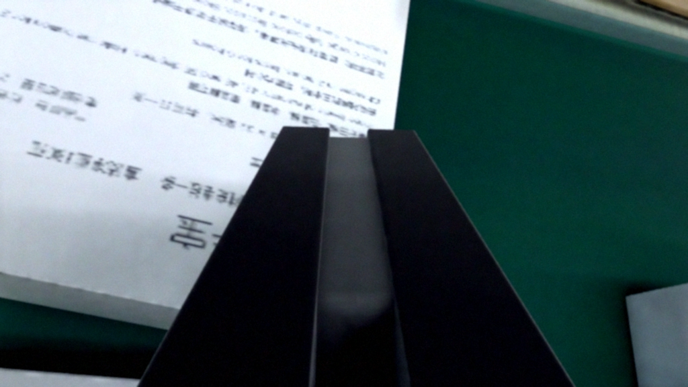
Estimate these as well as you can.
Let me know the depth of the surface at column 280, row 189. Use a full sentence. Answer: The surface at column 280, row 189 is at a depth of 4.3 cm.
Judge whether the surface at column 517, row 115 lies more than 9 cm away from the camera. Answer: yes
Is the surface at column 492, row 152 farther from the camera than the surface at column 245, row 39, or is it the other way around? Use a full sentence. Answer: Of the surface at column 492, row 152 and the surface at column 245, row 39, the more distant from the viewpoint is the surface at column 492, row 152.
